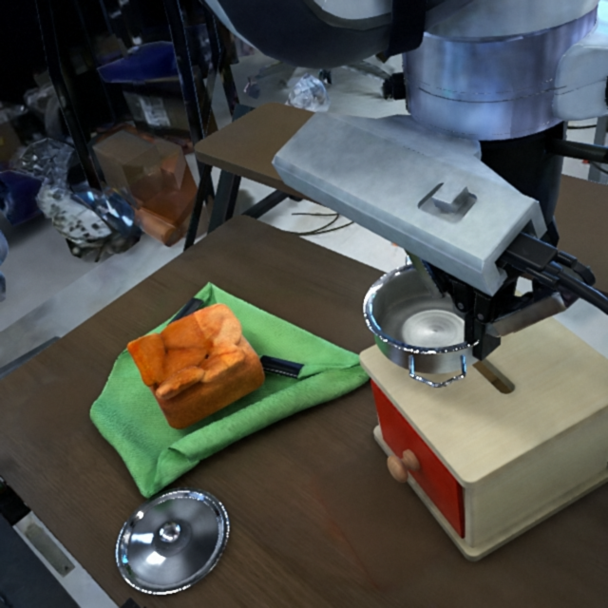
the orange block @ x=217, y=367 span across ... 4.1 inches
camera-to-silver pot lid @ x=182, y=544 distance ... 21.8 inches
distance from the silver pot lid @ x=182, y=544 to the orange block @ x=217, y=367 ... 6.3 inches
